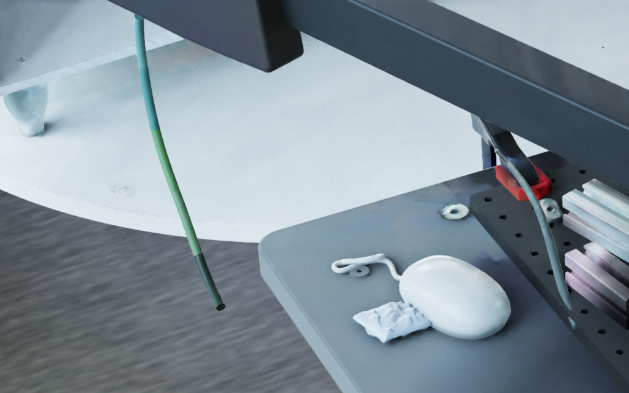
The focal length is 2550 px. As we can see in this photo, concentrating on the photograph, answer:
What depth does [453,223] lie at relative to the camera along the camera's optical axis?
1.838 m

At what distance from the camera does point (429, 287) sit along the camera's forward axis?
1732 millimetres

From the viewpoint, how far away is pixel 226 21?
53.29 inches

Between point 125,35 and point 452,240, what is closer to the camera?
point 452,240

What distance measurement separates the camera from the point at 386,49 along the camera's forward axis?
1.296 metres

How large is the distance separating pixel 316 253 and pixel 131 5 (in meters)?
0.455

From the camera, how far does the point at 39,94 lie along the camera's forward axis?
223.1cm

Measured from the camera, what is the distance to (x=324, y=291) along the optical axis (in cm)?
178.1

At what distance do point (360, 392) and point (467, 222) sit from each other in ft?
0.675

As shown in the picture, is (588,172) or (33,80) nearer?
(588,172)

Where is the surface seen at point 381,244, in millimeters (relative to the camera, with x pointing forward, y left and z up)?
(1823, -48, -34)

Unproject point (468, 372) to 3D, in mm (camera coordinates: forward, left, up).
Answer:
(1693, -103, -117)

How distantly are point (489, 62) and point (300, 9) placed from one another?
138 mm

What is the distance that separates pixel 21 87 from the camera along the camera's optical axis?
86.85 inches

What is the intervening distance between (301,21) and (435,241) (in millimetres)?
506

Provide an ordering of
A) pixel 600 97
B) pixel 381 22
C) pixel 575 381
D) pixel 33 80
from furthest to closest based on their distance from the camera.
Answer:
pixel 33 80
pixel 575 381
pixel 381 22
pixel 600 97

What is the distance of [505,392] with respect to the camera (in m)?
1.673
